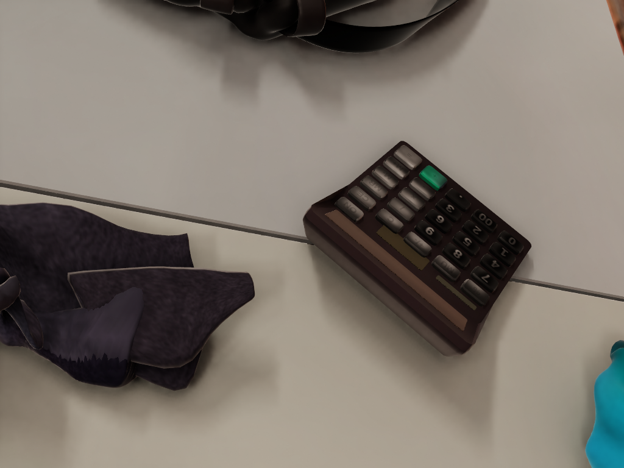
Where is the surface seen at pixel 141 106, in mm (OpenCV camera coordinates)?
(-112, -84, 452)

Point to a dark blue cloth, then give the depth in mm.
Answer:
(93, 295), 336 mm

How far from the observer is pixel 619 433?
362 mm

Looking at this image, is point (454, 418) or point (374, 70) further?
point (374, 70)

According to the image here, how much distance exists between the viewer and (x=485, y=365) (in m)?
0.421

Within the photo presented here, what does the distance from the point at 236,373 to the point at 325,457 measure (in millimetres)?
65

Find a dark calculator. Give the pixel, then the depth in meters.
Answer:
(401, 234), 0.428 meters

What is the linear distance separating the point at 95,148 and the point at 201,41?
0.126 m

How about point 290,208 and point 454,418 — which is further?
point 290,208

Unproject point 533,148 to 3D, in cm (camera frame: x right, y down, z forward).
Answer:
(17.5, -6.7, 54.4)

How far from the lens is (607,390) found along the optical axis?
0.368m

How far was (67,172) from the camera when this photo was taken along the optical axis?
1.345ft

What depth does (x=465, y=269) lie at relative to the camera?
0.431m

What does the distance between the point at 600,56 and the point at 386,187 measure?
32.0 centimetres

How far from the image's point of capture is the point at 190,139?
0.450 metres

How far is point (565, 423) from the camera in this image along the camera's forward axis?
1.364 feet

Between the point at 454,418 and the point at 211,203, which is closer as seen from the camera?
the point at 454,418

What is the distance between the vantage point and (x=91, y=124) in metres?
0.433

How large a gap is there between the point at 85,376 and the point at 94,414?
0.022m
